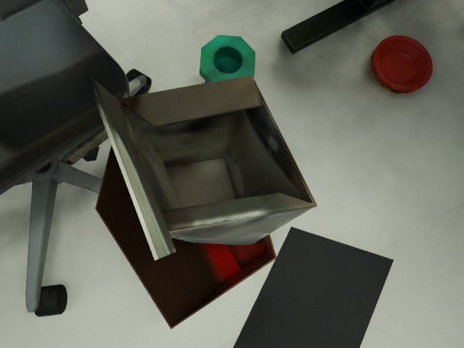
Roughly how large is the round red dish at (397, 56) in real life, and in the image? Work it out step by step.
True size: about 17.4 cm
Edges: (375, 49), (430, 77)
Apparent size = sqrt((430 - 375)^2 + (77 - 49)^2) = 62 px
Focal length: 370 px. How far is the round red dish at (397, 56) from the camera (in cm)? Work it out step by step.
Depth = focal length * true size / apparent size = 370 * 17.4 / 62 = 103.8 cm
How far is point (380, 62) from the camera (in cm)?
108.2
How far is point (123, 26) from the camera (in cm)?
107.3
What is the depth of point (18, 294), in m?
0.899
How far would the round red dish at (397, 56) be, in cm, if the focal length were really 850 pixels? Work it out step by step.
Depth = focal length * true size / apparent size = 850 * 17.4 / 62 = 238.5 cm
